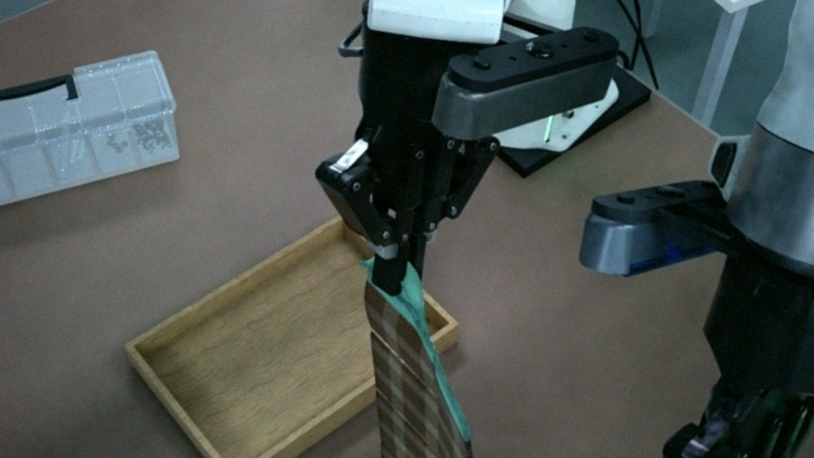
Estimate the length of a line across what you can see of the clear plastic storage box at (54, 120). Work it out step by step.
True size ~ 14.6 cm
Edge pixels: (45, 80), (71, 186)
Apparent size = sqrt((71 - 45)**2 + (186 - 80)**2) = 109 px
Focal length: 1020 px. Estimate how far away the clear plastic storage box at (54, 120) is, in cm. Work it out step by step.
Depth = focal length * true size / apparent size = 1020 * 14.6 / 109 = 136.6 cm
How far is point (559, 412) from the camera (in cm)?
120.2
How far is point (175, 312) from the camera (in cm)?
127.8
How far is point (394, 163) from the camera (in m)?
0.58
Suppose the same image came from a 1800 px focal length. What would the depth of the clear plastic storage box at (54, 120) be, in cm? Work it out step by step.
Depth = focal length * true size / apparent size = 1800 * 14.6 / 109 = 241.1 cm
